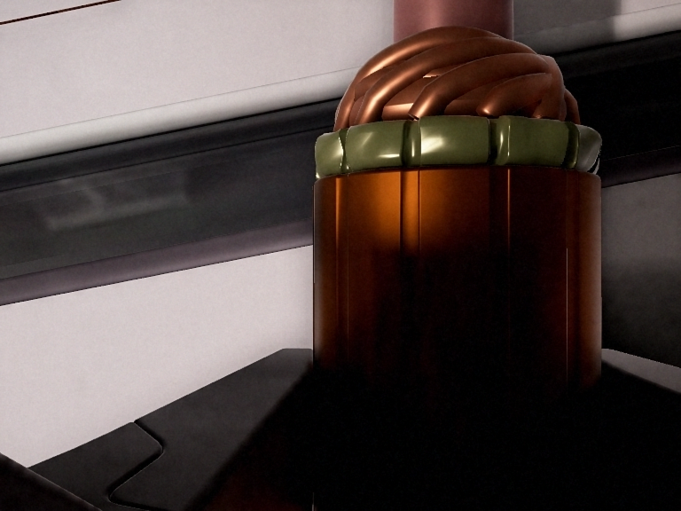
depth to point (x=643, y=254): 9.7 centimeters
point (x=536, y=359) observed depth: 6.6 centimeters
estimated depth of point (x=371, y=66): 7.4 centimeters
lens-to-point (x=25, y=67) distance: 9.8 centimeters
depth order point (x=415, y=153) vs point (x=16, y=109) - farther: point (x=16, y=109)
